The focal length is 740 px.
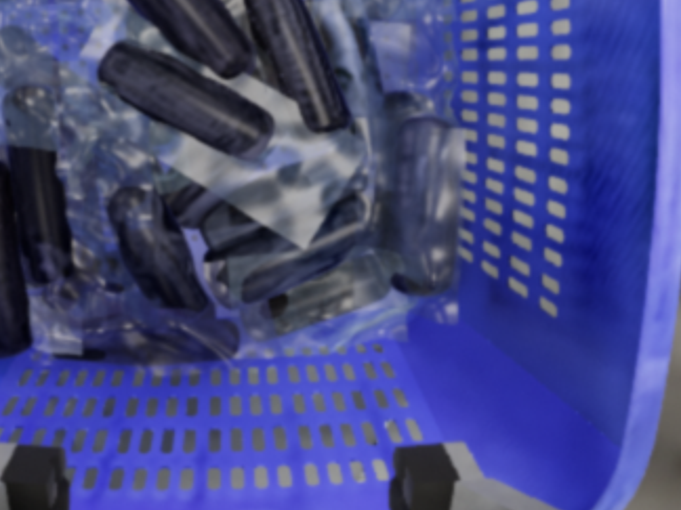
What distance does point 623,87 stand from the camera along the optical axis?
1.015ft

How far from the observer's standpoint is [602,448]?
339mm

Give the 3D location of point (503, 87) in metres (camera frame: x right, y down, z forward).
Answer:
(0.101, -0.100, 0.432)

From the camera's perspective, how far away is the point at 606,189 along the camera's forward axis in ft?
1.089

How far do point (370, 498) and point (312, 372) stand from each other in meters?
0.231

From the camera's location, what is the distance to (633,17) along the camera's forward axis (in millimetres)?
294

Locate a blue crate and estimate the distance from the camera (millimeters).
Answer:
(629, 103), 306 millimeters

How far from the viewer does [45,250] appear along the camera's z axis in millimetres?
459

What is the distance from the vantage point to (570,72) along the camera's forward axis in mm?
354

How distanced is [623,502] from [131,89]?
1.224 feet

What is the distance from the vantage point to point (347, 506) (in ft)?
1.223

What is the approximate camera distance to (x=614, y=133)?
32.1cm

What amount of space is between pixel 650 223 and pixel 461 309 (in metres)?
0.231

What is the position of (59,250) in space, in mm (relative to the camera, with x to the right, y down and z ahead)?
(-186, -1, 465)
